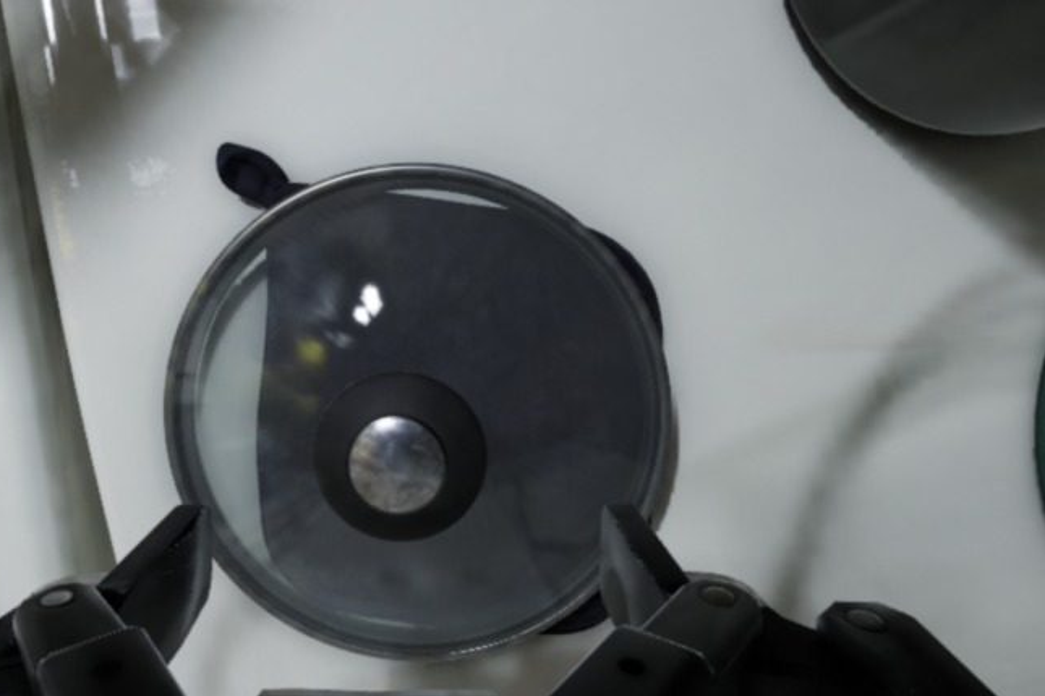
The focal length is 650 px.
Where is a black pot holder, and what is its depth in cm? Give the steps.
Pixel: (263, 172)
Edge pixels: (243, 197), (270, 157)
Apparent size = sqrt((270 - 243)^2 + (197 - 157)^2) = 48 px
Actual size: about 1.8 cm
Depth = focal length * actual size / apparent size = 650 * 1.8 / 48 = 24.4 cm
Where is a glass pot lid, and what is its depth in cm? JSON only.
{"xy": [371, 400], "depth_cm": 19.4}
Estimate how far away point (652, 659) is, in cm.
7.5
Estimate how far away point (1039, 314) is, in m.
0.282
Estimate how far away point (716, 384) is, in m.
0.272
